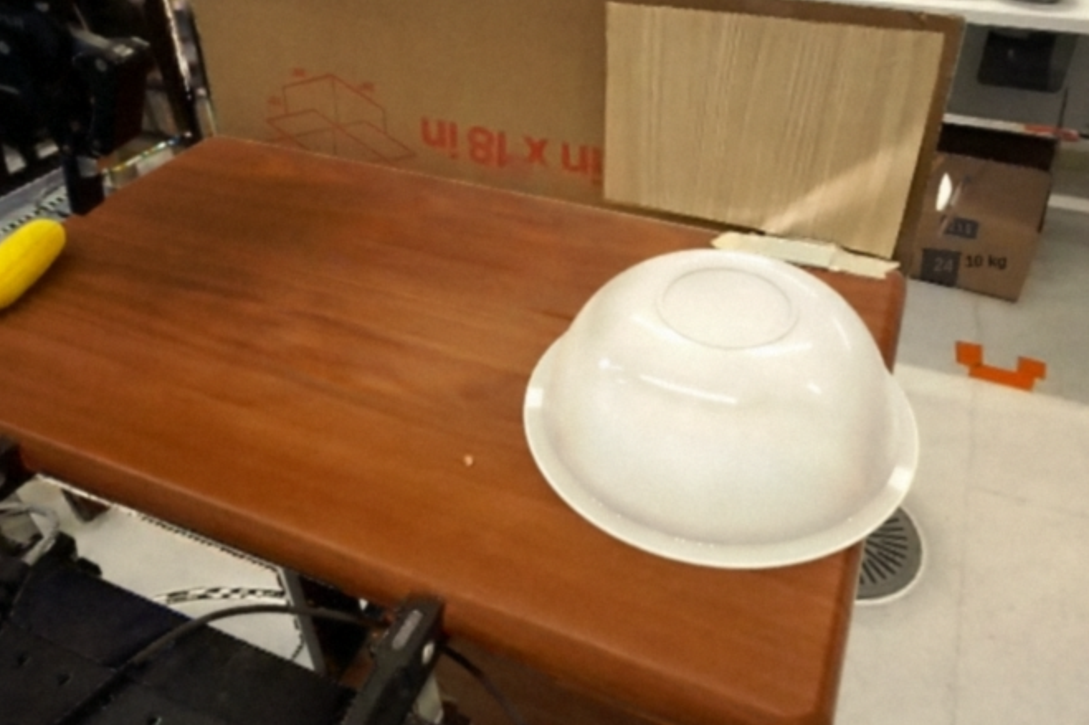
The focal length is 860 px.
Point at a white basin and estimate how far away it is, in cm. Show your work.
Position in the image: (683, 374)
Edge pixels: (586, 302), (867, 534)
Apparent span = √((867 − 586)² + (534 − 302)²) = 364 px
Physical span ≈ 17.4 cm
Depth = focal length × physical span ÷ apparent span = 860 × 17.4 ÷ 364 = 41.1 cm
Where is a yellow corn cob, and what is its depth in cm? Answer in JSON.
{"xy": [22, 271], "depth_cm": 55.9}
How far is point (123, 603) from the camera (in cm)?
42.7
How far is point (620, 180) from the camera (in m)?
0.65
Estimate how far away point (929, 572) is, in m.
1.28
